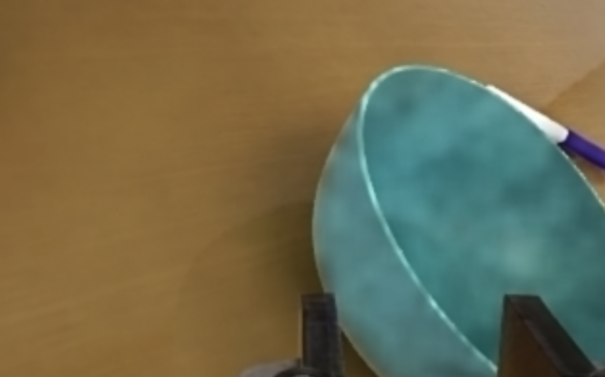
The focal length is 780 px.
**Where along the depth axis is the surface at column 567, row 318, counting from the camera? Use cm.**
The camera is 38 centimeters from the surface at column 567, row 318.

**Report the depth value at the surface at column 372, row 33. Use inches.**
That's 20 inches.

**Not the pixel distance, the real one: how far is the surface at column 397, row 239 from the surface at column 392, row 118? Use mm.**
Close to 61 millimeters.

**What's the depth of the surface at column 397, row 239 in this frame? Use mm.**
The camera is 390 millimeters from the surface at column 397, row 239.

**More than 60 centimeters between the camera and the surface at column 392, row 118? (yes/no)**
No

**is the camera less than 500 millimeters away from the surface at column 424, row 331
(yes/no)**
Yes

